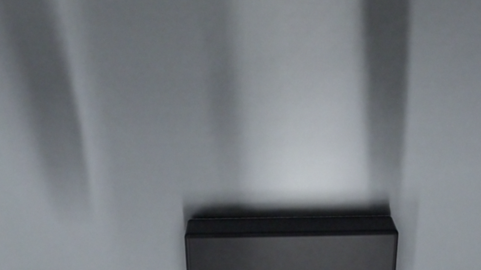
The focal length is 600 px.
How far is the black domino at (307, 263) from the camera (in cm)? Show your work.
True span ≈ 4.3 cm
Edges: (186, 266), (396, 262)
Span in pixels = √((396 − 186)² + (266 − 262)²) = 210 px
Distance = focal length × true span ÷ span in pixels = 600 × 4.3 ÷ 210 = 12.3 cm
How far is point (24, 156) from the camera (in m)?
0.122
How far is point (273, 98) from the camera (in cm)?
11.8
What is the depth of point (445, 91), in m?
0.118
